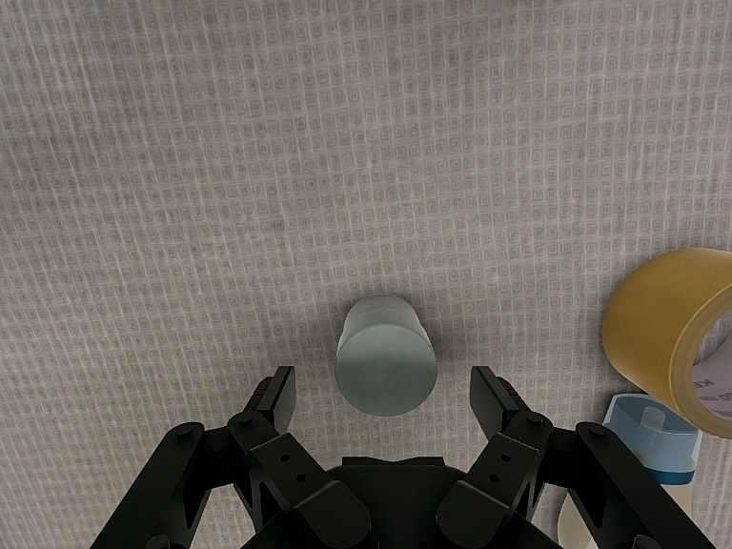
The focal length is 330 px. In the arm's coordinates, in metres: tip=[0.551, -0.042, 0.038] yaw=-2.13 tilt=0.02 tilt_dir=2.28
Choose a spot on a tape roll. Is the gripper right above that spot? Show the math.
Tape roll: at (686, 286)
Where the gripper would land: (379, 337)
Gap right in the picture ~ 0.159 m
Gap up in the picture ~ 0.043 m
Picture right, in the arm's axes = (cos(yaw), sin(yaw)) = (cos(-2.13), sin(-2.13)) = (-0.531, -0.848)
Picture up, in the arm's axes = (-sin(yaw), cos(yaw)) = (0.848, -0.531)
Move = gap right * picture right + gap up * picture up = 0.159 * (-0.531, -0.848) + 0.043 * (0.848, -0.531) = (-0.048, -0.158) m
New position = tip + move = (0.551, -0.042) + (-0.048, -0.158) = (0.503, -0.200) m
Length of the move = sqrt((-0.048)**2 + (-0.158)**2) = 0.165 m
Lined up (within 0.02 m)? 0.165 >= 0.02, so no
